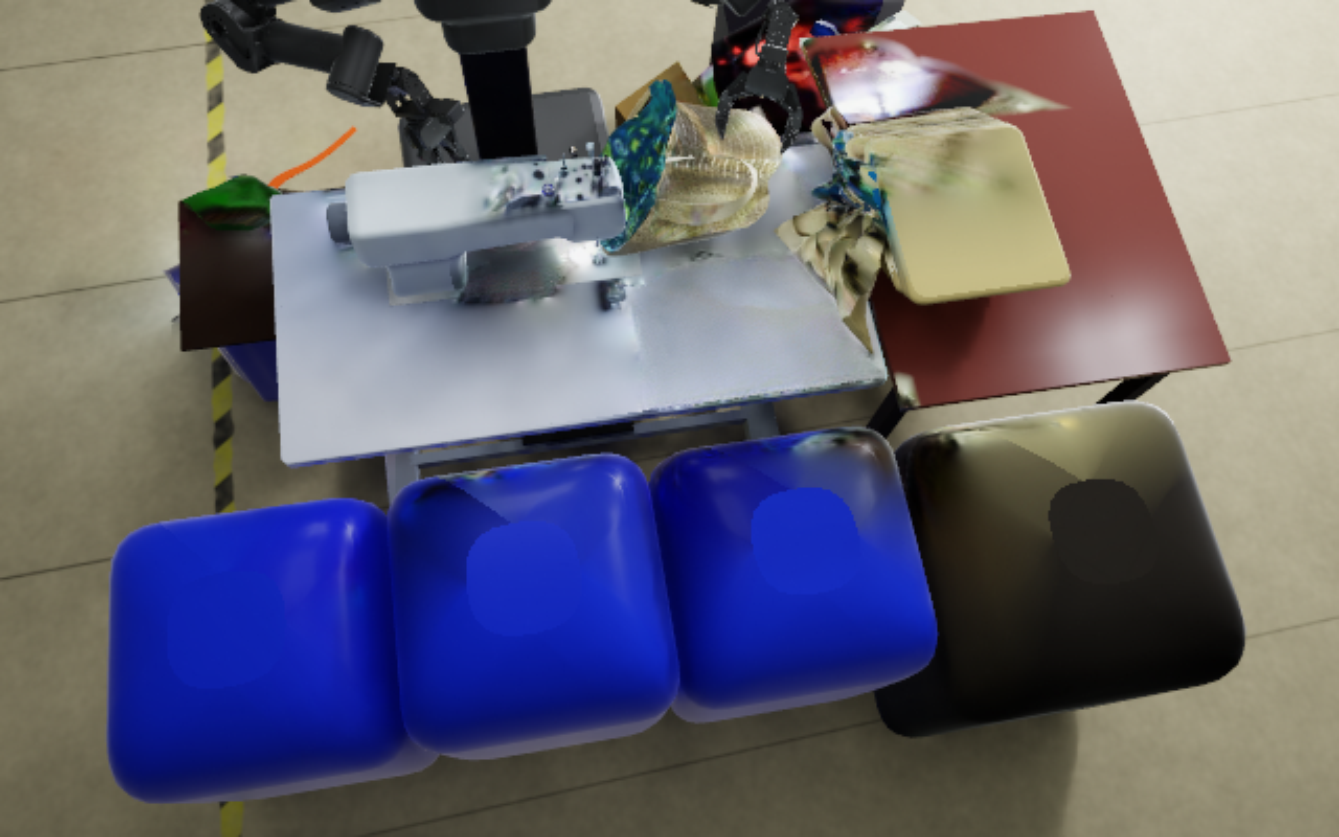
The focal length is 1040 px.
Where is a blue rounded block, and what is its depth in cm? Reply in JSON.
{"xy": [536, 612], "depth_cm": 180.4}
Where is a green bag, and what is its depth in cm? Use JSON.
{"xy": [252, 201], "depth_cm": 228.7}
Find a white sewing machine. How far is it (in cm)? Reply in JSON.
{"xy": [446, 239], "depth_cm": 193.6}
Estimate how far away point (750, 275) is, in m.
2.169
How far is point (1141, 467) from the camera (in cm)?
200.8
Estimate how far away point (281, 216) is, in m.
2.156
